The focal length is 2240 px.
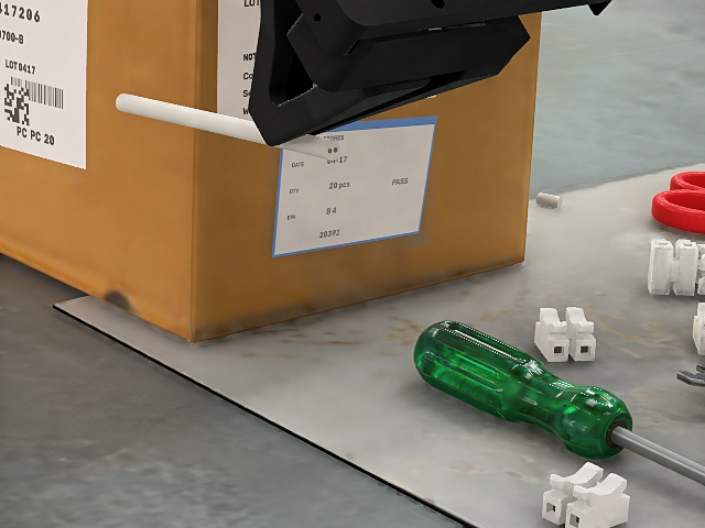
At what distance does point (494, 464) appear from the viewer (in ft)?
2.297

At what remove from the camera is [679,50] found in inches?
50.41

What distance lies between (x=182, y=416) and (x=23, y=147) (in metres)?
0.165

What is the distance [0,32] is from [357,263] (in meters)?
0.162

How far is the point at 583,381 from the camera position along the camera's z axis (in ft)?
2.533

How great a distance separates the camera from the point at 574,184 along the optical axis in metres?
1.003

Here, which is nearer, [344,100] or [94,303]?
[344,100]

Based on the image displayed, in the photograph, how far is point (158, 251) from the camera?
2.604 feet

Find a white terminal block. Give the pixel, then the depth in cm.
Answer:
(553,342), 78.5 cm

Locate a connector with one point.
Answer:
[608, 504]

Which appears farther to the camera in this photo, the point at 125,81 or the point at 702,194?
the point at 702,194

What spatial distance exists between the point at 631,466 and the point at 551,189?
0.306 metres

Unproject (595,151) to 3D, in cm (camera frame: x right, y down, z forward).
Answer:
(11.5, -5.4, 106.4)

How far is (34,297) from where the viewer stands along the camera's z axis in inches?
32.81

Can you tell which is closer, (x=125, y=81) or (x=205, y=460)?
(x=205, y=460)

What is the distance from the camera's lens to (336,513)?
2.182 ft

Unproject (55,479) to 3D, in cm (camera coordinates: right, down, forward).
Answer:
(-9.0, 6.5, 67.9)

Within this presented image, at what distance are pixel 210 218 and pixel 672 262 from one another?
0.190m

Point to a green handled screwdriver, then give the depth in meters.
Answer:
[454, 345], 0.745 meters

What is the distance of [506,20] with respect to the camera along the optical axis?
0.604 metres
